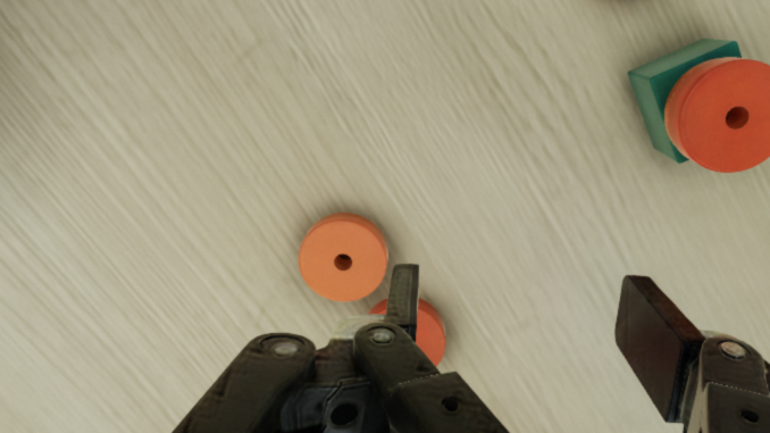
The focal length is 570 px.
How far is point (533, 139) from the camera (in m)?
0.229
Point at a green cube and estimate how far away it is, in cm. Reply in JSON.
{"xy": [655, 93], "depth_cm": 20.0}
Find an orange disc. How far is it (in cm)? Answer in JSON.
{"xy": [357, 239], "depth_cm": 22.9}
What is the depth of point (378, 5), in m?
0.214
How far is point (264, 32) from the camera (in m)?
0.217
